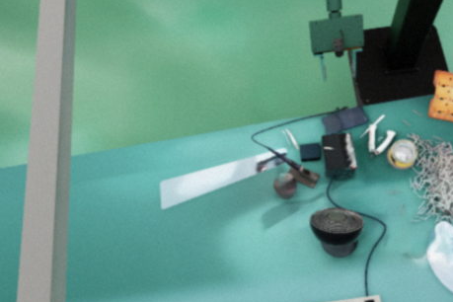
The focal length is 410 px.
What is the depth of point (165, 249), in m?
1.567
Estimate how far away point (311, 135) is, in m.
1.660
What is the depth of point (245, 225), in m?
1.563
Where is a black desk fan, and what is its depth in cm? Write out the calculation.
Location: (335, 226)
Edge pixels: (310, 221), (358, 239)
Apparent size = sqrt((358 - 310)**2 + (239 - 221)**2) = 51 px
True size ~ 17.6 cm
Distance = focal length * true size / apparent size = 410 * 17.6 / 51 = 141.5 cm
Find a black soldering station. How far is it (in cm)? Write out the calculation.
Location: (333, 159)
Edge pixels: (335, 134), (341, 175)
Apparent size = sqrt((341 - 335)**2 + (175 - 134)**2) = 41 px
True size ~ 15.6 cm
Distance = focal length * true size / apparent size = 410 * 15.6 / 41 = 156.0 cm
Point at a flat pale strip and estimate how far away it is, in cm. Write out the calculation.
Location: (235, 172)
Edge pixels: (216, 166), (223, 186)
Apparent size = sqrt((223 - 216)**2 + (186 - 166)**2) = 21 px
True size ~ 8.9 cm
Distance = focal length * true size / apparent size = 410 * 8.9 / 21 = 173.8 cm
